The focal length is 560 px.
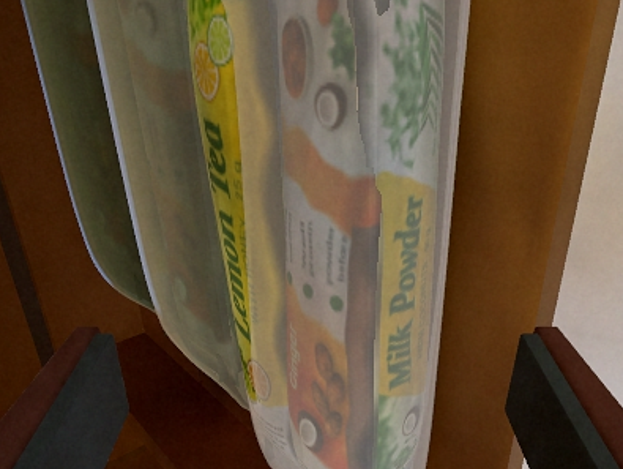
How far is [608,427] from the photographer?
8.0 cm

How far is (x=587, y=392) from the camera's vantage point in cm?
8.7

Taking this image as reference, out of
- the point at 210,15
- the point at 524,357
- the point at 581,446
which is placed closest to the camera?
the point at 581,446

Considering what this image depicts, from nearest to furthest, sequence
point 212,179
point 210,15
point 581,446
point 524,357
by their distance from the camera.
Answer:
point 581,446 → point 524,357 → point 210,15 → point 212,179

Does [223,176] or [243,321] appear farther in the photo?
[243,321]

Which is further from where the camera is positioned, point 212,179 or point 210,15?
point 212,179

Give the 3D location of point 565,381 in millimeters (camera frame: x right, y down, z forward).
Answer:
(42, 24, 91)

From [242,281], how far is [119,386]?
95mm

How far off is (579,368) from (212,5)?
0.14m

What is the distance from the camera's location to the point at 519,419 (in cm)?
10.3

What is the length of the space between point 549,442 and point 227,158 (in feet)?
0.42

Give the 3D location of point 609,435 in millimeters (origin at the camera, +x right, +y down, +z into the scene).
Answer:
(43, 29, 78)

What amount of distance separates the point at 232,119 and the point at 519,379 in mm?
113

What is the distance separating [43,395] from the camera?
87 millimetres

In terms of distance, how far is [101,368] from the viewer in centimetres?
9.9

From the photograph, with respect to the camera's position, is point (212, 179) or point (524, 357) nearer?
point (524, 357)

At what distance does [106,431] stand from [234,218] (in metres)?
0.10

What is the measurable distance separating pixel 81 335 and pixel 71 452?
0.02 m

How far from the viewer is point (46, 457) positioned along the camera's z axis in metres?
0.08

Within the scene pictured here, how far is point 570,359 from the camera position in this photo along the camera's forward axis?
9.5 cm

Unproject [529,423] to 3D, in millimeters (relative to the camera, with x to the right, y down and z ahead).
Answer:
(39, 34, 98)

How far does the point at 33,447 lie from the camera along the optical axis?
0.08 m

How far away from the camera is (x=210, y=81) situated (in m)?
0.17
